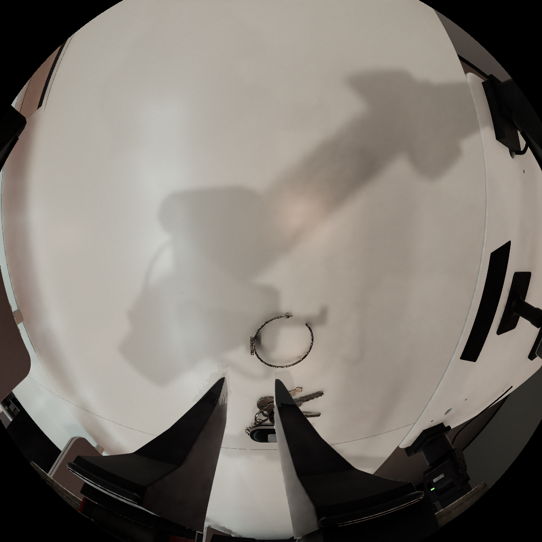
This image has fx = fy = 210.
What is the range offset of the spot at pixel (216, 491) behind the spot at pixel (491, 218)? (Unit: centimetres) Digits only.
16.8
The spot at pixel (438, 202) is how far from the camera? (Unit: centimetres) Digits only.
14.9
Find the distance between the spot at pixel (72, 256) and the spot at pixel (364, 276). (Unit: centimetres) Digits only.
29.1
